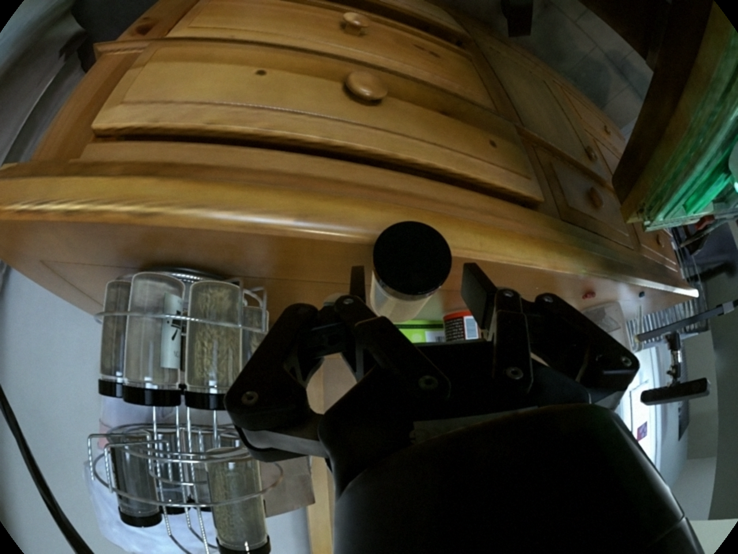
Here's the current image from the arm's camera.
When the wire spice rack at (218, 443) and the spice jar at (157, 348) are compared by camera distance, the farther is the wire spice rack.
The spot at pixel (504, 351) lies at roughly 8.5 cm from the camera.
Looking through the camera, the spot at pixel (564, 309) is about 11.2 cm away.
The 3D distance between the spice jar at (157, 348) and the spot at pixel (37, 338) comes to 72.1 cm.
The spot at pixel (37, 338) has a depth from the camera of 41.2 cm.
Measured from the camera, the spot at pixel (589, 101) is 88.9 cm away.
